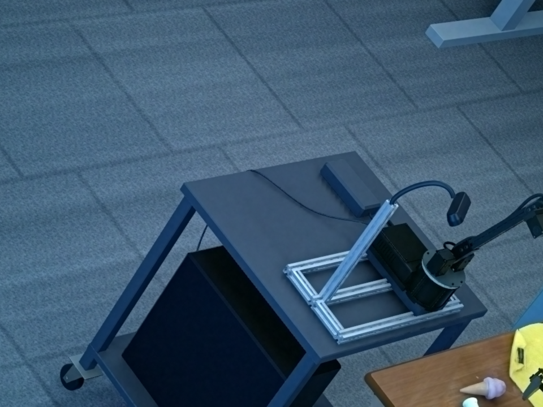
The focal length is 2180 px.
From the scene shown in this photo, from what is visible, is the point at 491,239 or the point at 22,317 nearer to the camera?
the point at 491,239

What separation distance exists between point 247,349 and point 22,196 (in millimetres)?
960

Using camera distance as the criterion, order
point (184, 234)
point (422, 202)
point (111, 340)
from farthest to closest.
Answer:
point (422, 202) → point (184, 234) → point (111, 340)

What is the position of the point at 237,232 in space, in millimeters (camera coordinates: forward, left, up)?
(4333, 67, -58)

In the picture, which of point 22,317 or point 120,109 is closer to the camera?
point 22,317

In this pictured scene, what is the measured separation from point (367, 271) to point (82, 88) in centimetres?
136.2

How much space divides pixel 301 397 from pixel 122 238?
91.6 centimetres

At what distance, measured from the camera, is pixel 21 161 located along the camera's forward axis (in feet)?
17.13

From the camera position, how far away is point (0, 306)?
189.73 inches

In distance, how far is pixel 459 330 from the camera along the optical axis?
15.035 feet

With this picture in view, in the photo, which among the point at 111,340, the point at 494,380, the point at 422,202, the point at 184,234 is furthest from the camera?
the point at 422,202

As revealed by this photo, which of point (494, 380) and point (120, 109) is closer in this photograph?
point (494, 380)

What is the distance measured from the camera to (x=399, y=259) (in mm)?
4387

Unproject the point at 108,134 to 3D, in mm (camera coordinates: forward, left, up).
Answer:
(5461, 410, 173)

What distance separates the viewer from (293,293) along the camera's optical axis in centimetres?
427.8

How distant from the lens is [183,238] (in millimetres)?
5308

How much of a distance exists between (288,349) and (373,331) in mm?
211

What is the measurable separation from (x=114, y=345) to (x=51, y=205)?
0.59 m

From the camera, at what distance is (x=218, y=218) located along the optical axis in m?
4.33

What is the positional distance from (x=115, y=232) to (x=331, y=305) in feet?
3.36

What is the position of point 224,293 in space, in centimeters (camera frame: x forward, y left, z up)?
(443.6, 9.5, -18.3)

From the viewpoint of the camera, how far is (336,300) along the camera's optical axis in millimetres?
4296

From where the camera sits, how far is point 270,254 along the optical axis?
170.61 inches
